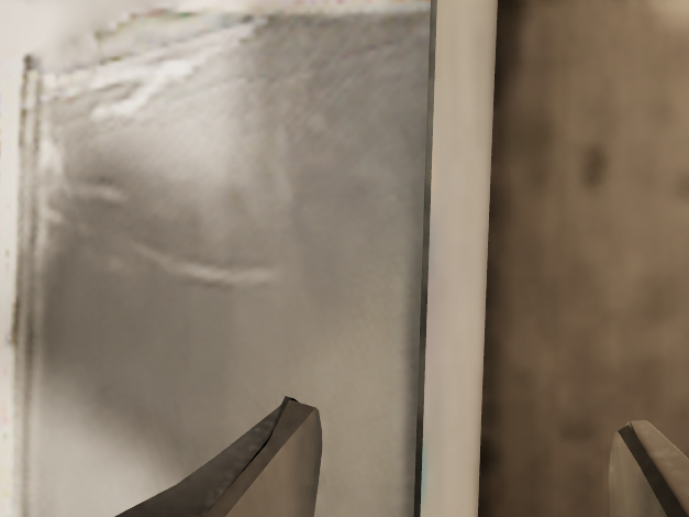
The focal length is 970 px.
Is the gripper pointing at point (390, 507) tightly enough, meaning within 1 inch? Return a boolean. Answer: False
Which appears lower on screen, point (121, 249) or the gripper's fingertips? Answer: The gripper's fingertips
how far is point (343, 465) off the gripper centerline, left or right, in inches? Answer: Left: 1.0 inches
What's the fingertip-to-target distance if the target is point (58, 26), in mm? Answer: Roughly 147 millimeters
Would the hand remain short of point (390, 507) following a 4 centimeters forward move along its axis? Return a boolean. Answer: False
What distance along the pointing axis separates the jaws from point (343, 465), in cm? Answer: Roughly 2.9 centimeters
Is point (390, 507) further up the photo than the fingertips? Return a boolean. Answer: False
